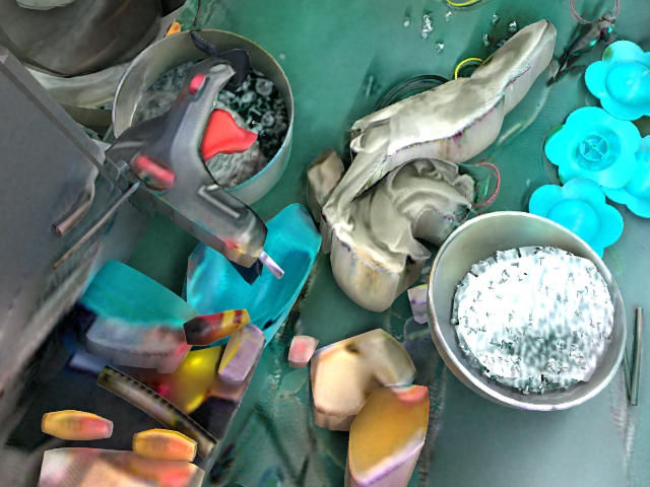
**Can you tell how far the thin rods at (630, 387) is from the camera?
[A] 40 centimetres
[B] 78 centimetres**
B

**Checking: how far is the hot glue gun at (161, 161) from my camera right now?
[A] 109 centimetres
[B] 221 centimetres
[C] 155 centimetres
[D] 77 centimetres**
D

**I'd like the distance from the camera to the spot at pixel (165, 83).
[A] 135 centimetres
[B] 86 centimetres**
B

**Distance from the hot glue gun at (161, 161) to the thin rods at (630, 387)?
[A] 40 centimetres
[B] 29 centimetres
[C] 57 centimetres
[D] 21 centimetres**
A

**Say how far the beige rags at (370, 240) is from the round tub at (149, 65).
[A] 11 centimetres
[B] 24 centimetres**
B

